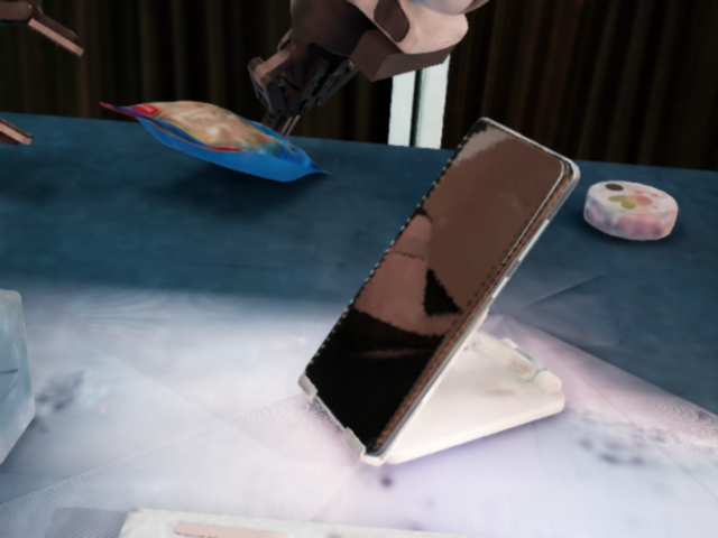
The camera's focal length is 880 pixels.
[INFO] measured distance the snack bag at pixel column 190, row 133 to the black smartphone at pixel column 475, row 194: 11.4 inches
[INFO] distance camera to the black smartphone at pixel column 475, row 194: 16.4 inches
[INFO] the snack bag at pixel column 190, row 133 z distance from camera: 25.1 inches
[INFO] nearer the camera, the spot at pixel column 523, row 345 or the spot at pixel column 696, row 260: The spot at pixel column 523, row 345
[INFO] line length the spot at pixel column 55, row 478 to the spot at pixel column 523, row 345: 10.7 inches
